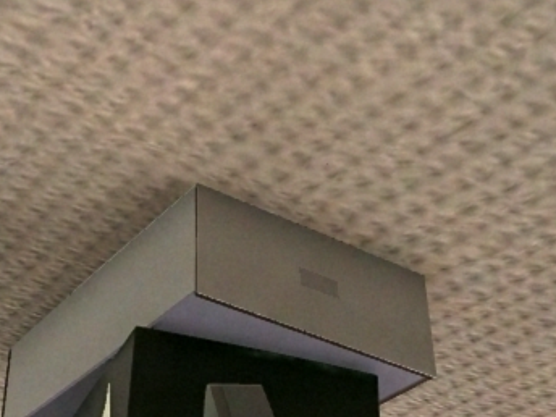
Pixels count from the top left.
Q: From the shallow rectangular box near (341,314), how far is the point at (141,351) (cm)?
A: Roughly 6.6 centimeters.
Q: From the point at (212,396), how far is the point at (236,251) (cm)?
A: Roughly 22.5 centimeters.
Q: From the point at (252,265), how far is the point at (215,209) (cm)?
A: Roughly 2.1 centimeters.
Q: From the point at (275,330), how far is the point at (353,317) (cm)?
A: Roughly 3.0 centimeters.
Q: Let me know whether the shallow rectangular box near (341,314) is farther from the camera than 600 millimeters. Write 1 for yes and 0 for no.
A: 0
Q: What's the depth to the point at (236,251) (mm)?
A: Roughly 374 millimeters.
